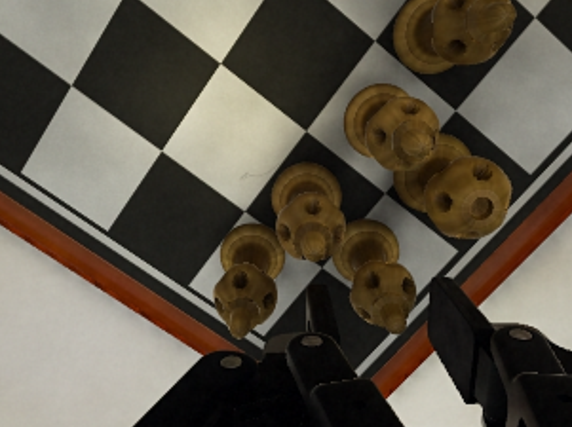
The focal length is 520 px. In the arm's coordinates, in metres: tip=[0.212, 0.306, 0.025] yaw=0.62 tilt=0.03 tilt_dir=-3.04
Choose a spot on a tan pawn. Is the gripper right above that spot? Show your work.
Tan pawn: pixel (363, 255)
Where the gripper would land: (356, 255)
Offset right in the picture ≈ 0.000 m
Offset up in the picture ≈ 0.007 m
Picture right, in the arm's axes = (cos(yaw), sin(yaw)) = (cos(0.62), sin(0.62)) = (0.814, 0.581)
Picture up, in the arm's axes = (-sin(yaw), cos(yaw)) = (-0.581, 0.814)
Move = offset right × picture right + offset up × picture up = 0.000 × (0.814, 0.581) + 0.007 × (-0.581, 0.814) = (-0.004, 0.006) m
Goal = tip + move = (0.212, 0.306) + (-0.004, 0.006) = (0.208, 0.312) m
Length of the move = √((-0.004)² + 0.006²) = 0.007 m
Lined up (within 0.02 m)? 0.007 < 0.02, so yes
